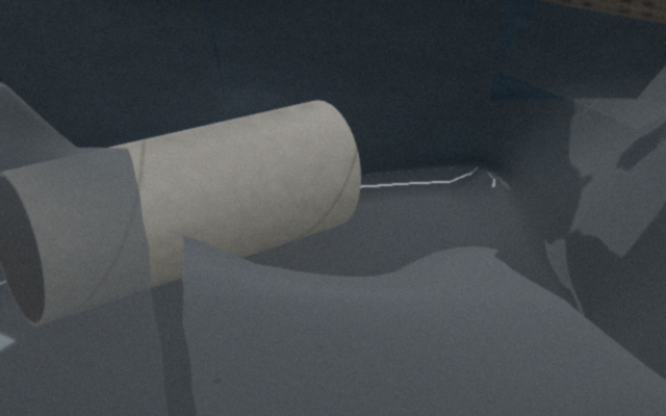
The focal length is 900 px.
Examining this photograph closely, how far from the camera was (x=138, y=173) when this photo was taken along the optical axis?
0.826ft

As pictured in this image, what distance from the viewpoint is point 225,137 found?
0.890 ft

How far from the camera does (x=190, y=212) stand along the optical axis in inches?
10.16

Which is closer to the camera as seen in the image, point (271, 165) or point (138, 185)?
point (138, 185)

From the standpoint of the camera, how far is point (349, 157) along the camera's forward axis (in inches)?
11.47

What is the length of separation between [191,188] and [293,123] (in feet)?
0.15

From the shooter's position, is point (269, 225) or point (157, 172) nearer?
point (157, 172)

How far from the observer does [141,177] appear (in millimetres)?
251

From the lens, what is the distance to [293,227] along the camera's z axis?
287 mm

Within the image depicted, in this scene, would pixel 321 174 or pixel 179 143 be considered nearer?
pixel 179 143

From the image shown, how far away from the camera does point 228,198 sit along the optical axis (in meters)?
0.27

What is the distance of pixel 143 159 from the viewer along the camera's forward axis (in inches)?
10.04

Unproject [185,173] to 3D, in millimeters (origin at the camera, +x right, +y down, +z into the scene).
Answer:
(-42, -10, 258)

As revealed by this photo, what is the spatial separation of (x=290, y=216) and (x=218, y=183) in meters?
0.03

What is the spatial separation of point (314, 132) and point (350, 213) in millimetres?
33

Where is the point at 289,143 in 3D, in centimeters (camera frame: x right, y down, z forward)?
(-1.3, -2.0, 28.0)

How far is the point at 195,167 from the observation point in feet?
0.85

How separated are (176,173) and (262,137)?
1.28 inches

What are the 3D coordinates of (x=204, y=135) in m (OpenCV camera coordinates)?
(-0.039, -0.022, 0.270)
